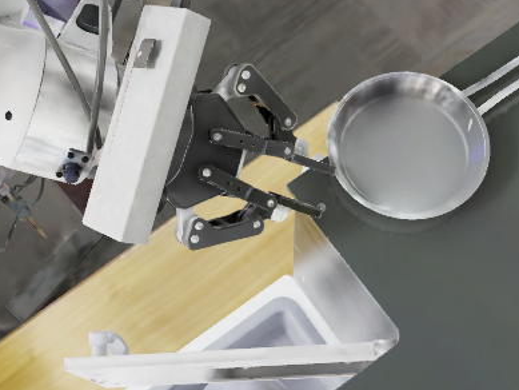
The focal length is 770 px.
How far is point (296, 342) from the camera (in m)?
1.001
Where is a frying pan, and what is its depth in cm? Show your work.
Pixel: (402, 166)
Edge pixels: (441, 80), (466, 200)
Apparent span = sqrt((466 - 441)^2 + (200 - 80)^2) = 123 px
True span ≈ 10.1 cm
Distance = focal length * true span / apparent span = 770 * 10.1 / 123 = 63.2 cm
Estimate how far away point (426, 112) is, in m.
0.639
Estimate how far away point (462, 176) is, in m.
0.614
